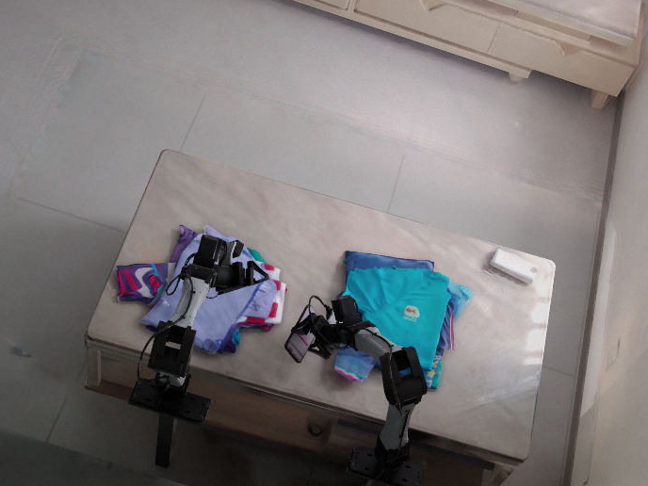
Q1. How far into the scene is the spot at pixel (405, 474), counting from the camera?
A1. 2.84 meters

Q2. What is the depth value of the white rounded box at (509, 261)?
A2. 3.28 meters

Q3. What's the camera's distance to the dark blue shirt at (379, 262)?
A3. 3.19 meters

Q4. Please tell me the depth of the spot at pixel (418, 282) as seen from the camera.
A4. 3.14 meters

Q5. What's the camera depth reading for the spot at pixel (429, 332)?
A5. 3.05 meters

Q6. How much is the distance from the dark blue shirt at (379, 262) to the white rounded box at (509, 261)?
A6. 0.43 meters

